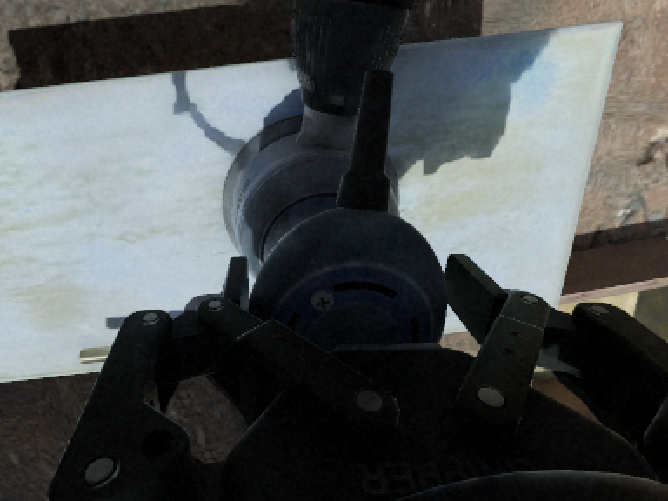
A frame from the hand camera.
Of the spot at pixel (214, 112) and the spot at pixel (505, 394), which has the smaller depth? the spot at pixel (505, 394)
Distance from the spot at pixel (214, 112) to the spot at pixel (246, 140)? 25 mm
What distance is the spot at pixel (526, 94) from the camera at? 248 mm
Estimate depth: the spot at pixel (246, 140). 231 mm
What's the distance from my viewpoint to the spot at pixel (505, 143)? 259 mm
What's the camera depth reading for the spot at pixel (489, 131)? 254 mm
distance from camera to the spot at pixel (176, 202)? 239 mm
